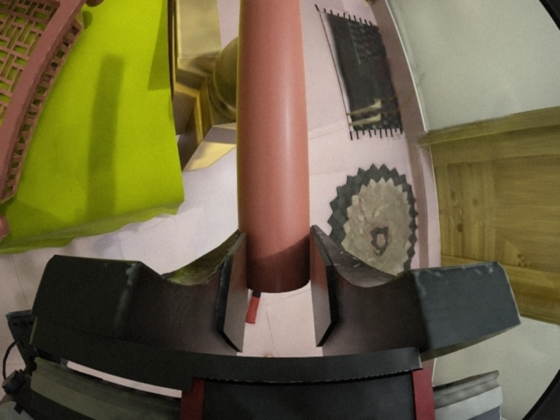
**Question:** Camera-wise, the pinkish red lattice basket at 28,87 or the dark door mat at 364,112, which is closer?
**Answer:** The pinkish red lattice basket is the nearer one.

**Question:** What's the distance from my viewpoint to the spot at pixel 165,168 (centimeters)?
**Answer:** Its depth is about 37.2 cm.

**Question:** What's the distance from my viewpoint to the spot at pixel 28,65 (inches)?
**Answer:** Around 6.2 in.

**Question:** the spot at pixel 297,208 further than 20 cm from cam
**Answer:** no

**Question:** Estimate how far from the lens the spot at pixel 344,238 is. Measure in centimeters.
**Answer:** The camera is 115.0 cm from the spot at pixel 344,238.

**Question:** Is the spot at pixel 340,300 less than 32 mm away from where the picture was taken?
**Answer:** no

